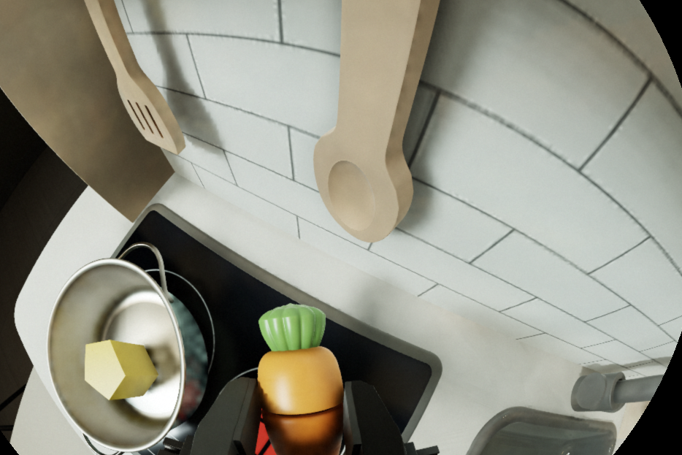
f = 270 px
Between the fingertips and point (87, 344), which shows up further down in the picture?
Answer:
The fingertips are further down in the picture.
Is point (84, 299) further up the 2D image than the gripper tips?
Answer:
Yes.
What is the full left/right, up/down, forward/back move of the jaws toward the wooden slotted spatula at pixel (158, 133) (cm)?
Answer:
That's 7.7 centimeters to the left, 11.6 centimeters up and 4.6 centimeters forward.
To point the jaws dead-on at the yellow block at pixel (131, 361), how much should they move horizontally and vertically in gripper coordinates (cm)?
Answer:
The in-plane displacement from the gripper axis to the yellow block at pixel (131, 361) amounts to 11.1 centimeters to the left and 1.8 centimeters down.
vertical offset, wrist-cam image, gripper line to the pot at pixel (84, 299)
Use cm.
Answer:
The pot is 0.8 centimeters up.
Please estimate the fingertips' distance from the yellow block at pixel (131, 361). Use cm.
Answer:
11.4 centimeters from the fingertips.
